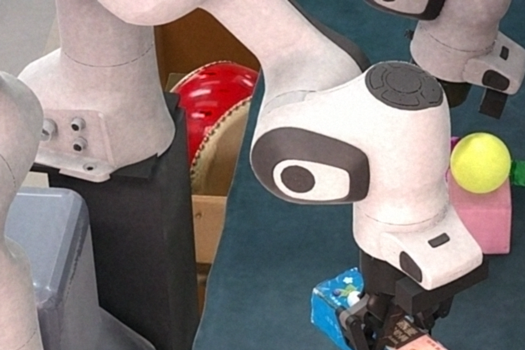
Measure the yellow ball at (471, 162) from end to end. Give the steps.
True span ≈ 6.6 cm
Edges: (450, 162), (510, 162)
Span in the image = 510 - 450 = 60 px
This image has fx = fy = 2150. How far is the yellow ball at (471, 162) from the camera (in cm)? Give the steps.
Distance = focal length · true span / span in the image = 2150 · 6.6 / 60 = 236.5 cm
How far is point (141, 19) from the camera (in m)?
1.838
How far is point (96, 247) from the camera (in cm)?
265.7
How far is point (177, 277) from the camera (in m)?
2.731
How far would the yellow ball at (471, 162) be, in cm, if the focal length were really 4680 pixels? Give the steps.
Distance = focal length · true span / span in the image = 4680 · 6.6 / 60 = 514.8 cm
